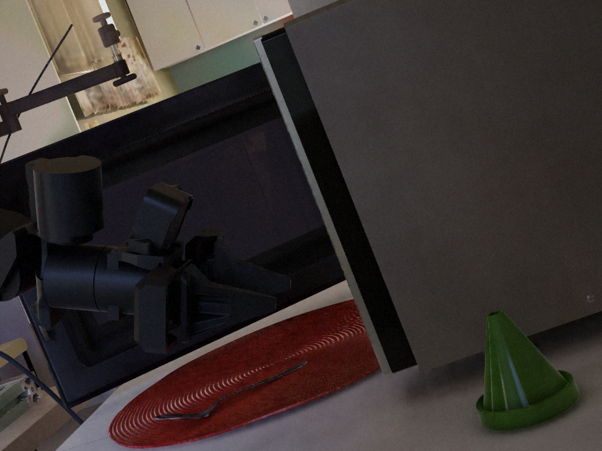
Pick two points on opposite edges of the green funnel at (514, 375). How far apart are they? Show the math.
Actual size: about 5.9 cm
Edge pixels: (478, 415), (539, 350)
Apparent size = sqrt((539 - 478)^2 + (415 - 350)^2) = 89 px
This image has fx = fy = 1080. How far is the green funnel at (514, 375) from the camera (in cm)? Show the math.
Distance = focal length * actual size / apparent size = 1080 * 5.9 / 89 = 71.6 cm
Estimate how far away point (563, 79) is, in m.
0.769
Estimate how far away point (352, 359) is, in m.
1.012
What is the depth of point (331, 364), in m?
1.024
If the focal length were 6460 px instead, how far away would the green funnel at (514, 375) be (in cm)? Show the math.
Distance = focal length * actual size / apparent size = 6460 * 5.9 / 89 = 428.2 cm
